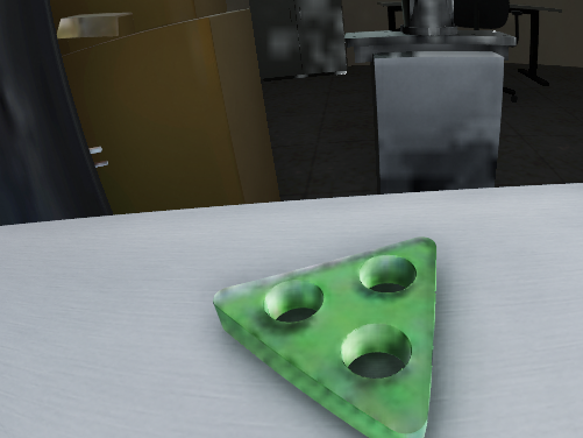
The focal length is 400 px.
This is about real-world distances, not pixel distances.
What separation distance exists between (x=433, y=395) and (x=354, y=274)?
32mm

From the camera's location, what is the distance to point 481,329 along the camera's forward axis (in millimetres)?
77

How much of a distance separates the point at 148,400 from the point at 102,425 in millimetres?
12

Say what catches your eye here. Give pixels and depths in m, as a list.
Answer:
- green triangle block (288, 350): 0.071 m

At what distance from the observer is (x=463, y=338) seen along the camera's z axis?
3.00 inches

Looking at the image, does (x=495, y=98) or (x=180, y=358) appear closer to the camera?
(x=180, y=358)

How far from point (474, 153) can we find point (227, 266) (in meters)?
0.386

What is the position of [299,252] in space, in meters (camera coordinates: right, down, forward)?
(0.002, 0.009, 0.112)

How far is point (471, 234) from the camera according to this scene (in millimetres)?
106

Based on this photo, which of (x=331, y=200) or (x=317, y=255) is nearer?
(x=317, y=255)

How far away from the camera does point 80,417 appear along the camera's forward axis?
71 millimetres

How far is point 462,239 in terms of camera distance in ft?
0.344

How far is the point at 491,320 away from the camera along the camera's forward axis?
0.257ft

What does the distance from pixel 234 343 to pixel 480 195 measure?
3.65 inches

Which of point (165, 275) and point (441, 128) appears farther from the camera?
point (441, 128)

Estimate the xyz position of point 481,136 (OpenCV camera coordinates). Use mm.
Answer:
(210, -92, 401)

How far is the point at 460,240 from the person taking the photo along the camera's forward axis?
0.105 meters

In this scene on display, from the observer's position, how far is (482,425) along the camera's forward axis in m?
0.058
